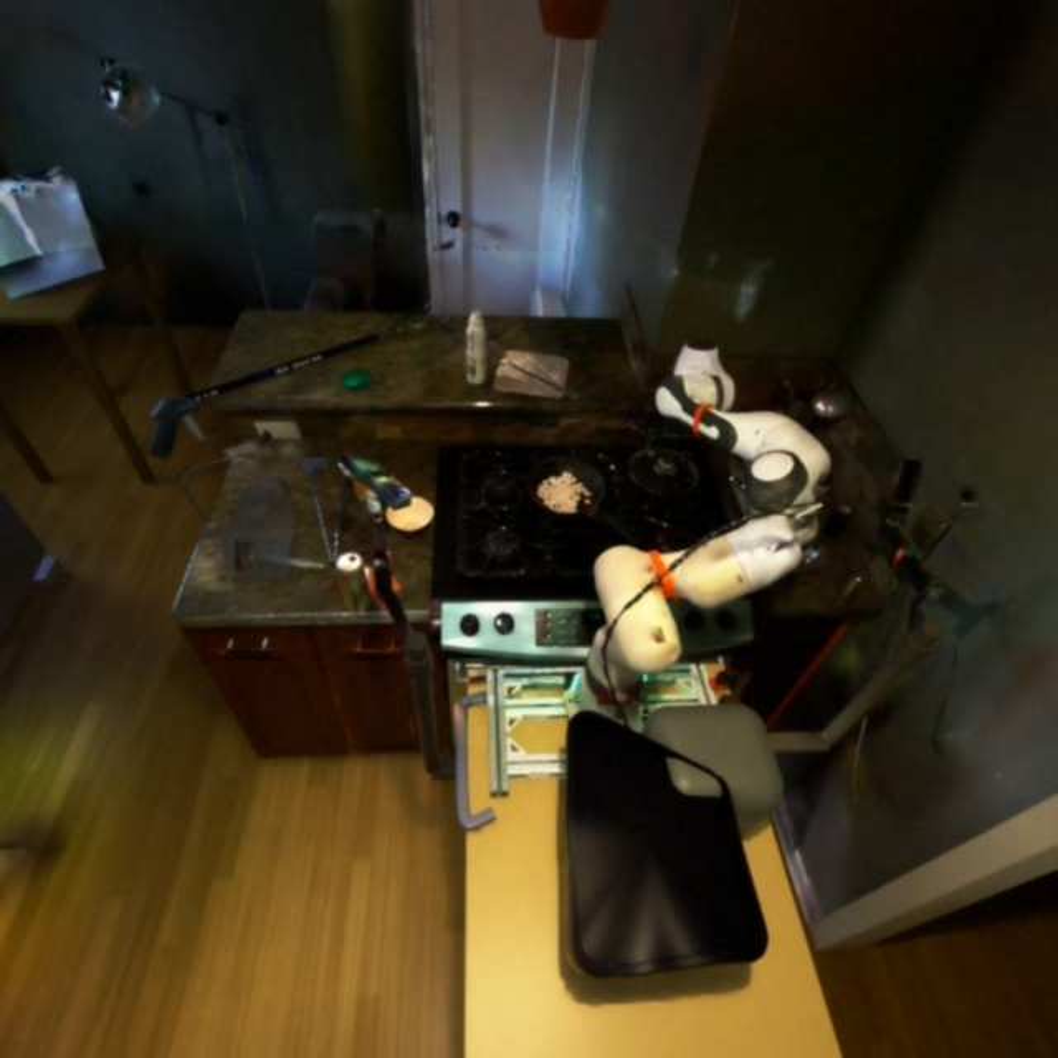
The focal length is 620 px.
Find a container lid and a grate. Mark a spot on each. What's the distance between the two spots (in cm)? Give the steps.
Container lid: pixel (625, 807), depth: about 102.2 cm
Grate: pixel (552, 519), depth: about 157.5 cm
Difference across the image: about 49.2 cm
Depth difference = 157.5 - 102.2 = 55.3 cm
Total distance = sqrt(difference across the image^2 + depth difference^2) = sqrt(49.2^2 + 55.3^2) = 74.0 cm
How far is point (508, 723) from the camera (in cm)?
131.9
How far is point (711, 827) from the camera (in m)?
1.01
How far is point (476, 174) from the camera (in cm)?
278.3
